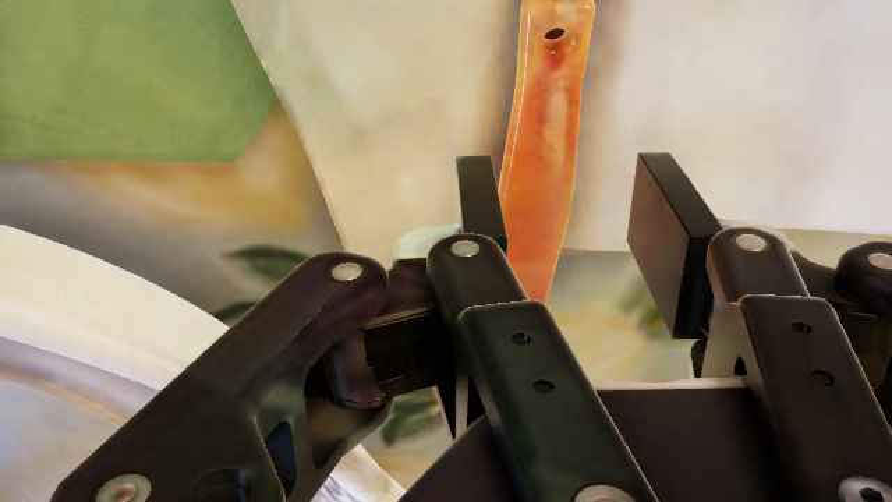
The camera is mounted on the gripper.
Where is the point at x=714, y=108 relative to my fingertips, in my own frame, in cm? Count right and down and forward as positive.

3.7, -1.2, 1.9

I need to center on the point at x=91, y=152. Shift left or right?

left

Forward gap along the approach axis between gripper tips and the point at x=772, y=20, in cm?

1.7

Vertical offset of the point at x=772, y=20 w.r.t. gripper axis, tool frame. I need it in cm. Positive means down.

-3.2

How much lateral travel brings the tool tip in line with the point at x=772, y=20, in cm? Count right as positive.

4.6

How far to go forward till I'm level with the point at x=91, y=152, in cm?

3.0

